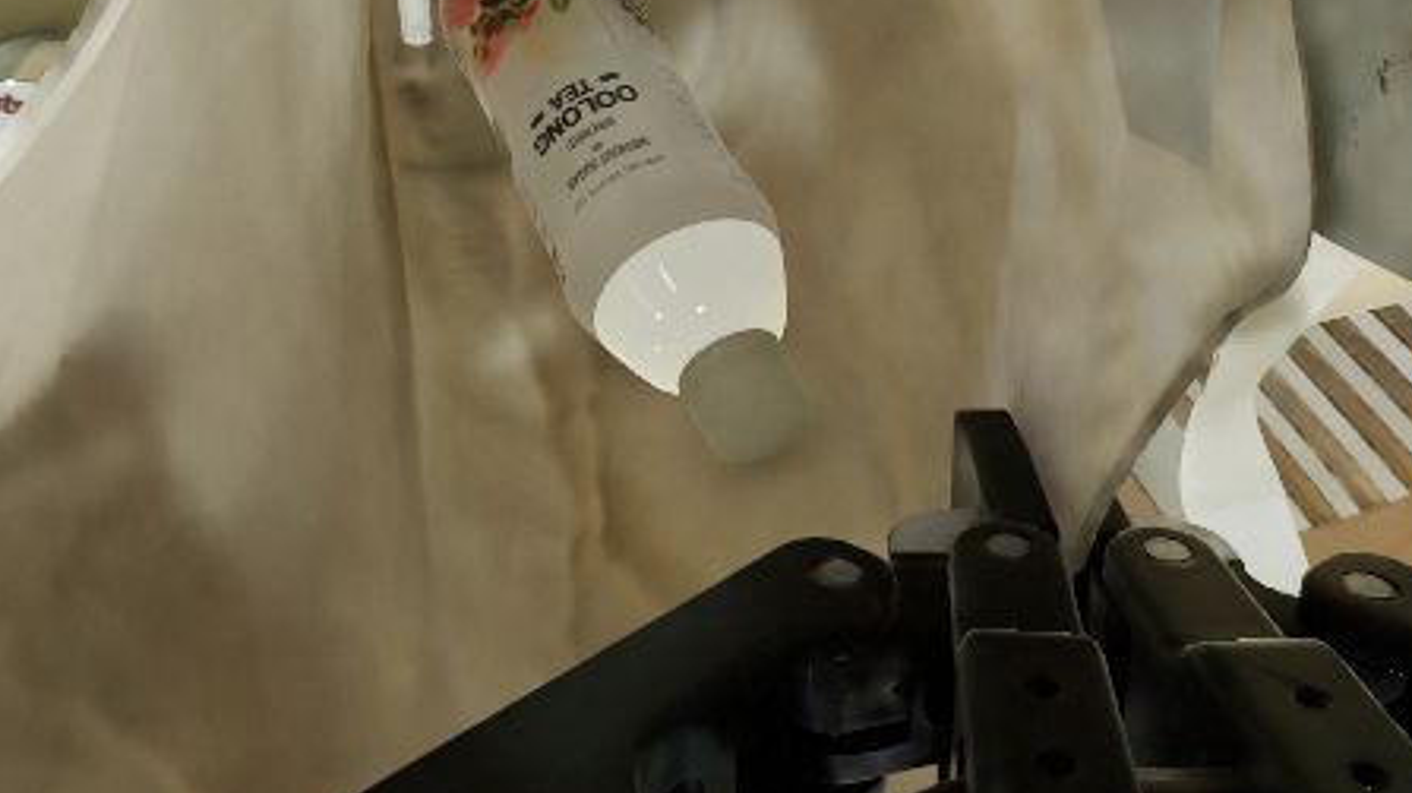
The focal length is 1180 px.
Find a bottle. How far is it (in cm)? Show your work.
Position in the image: (535, 39)
Edge pixels: (521, 192), (694, 95)
Size in pixels = √((694 - 521)² + (192 - 95)²) = 198 px
Physical size ≈ 6.1 cm
Depth = focal length × physical size / size in pixels = 1180 × 6.1 / 198 = 36.4 cm
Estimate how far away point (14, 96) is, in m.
0.453
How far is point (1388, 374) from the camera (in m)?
1.046
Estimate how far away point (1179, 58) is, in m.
0.099
